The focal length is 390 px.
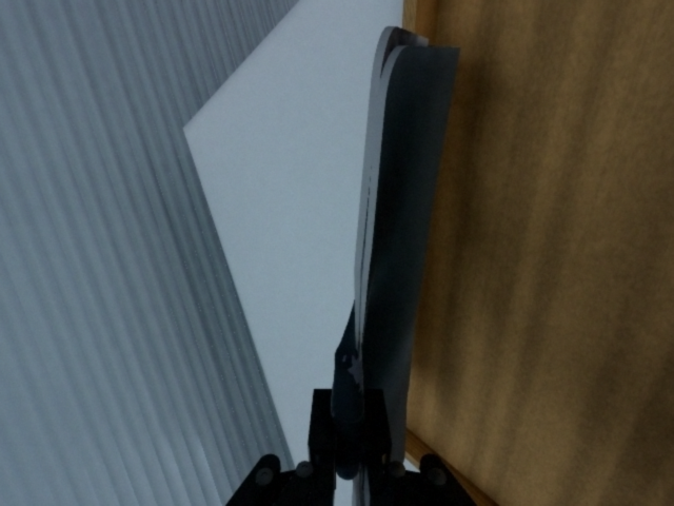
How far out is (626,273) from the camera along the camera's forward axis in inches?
6.37

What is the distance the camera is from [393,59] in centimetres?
8.0

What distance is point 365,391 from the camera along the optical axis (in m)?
0.12

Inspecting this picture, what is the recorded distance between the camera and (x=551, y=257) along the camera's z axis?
184 millimetres

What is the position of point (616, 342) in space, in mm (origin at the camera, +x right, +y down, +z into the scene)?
(125, 40, 173)

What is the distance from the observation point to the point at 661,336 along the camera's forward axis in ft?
0.52

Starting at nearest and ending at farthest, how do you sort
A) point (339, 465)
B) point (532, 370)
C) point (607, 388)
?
point (339, 465) → point (607, 388) → point (532, 370)

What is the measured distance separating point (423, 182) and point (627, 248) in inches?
3.82

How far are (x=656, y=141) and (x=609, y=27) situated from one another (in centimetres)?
4.5

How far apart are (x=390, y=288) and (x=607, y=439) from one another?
0.15m

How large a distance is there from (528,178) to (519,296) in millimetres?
62

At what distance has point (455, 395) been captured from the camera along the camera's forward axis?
262 mm

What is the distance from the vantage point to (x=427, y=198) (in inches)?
5.50

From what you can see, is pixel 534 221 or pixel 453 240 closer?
pixel 534 221

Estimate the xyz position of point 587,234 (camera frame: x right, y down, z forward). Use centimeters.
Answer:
(10.9, -0.8, 16.9)

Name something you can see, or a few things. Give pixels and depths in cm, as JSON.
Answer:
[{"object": "dark rectangular sheet", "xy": [392, 279], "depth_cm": 12.9}]

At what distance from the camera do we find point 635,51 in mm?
138

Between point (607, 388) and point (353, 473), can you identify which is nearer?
point (353, 473)
